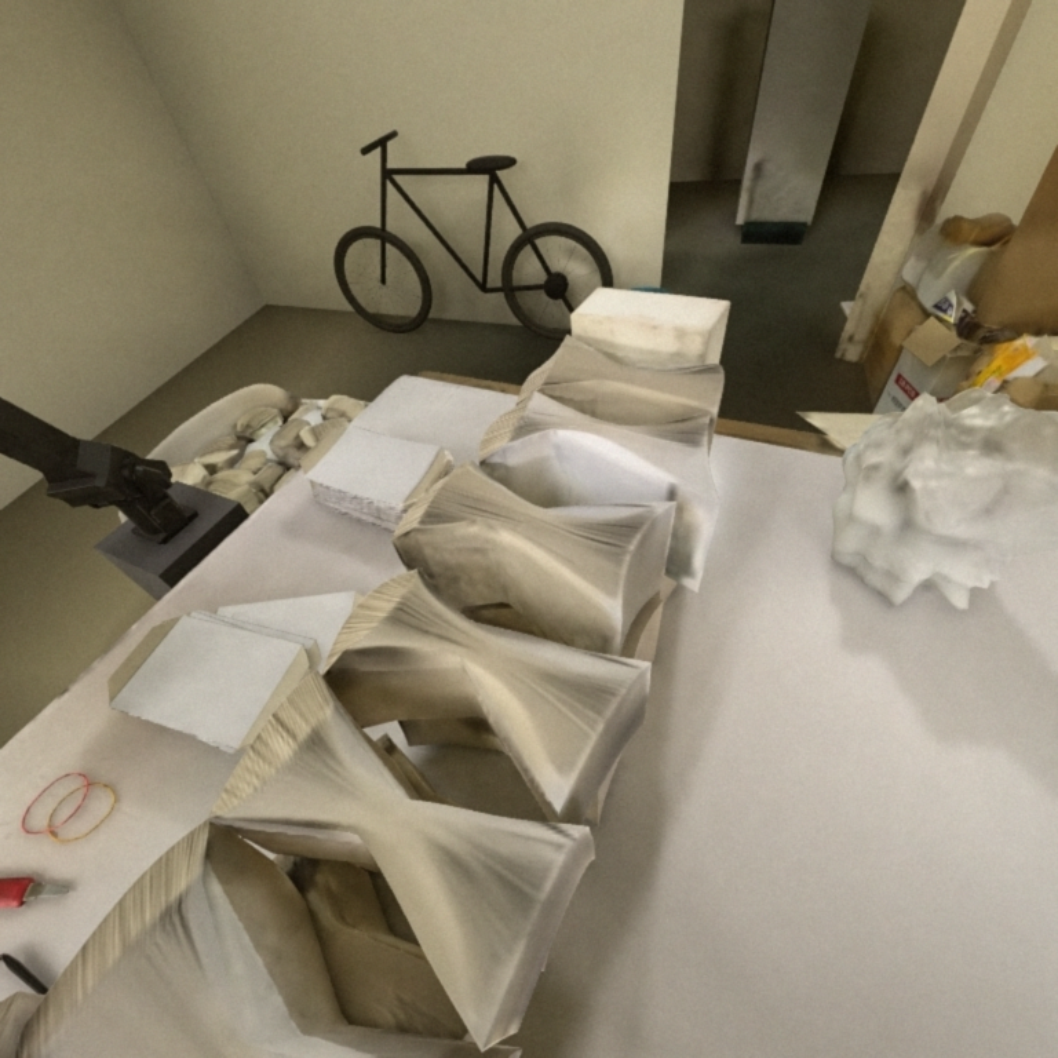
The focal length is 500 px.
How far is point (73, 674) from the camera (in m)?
1.671
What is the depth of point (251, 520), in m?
0.693
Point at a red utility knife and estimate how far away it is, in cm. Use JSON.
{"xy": [33, 890], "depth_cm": 41.4}
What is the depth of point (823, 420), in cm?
69.8
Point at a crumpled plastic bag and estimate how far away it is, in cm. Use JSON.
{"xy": [907, 506], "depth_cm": 46.8}
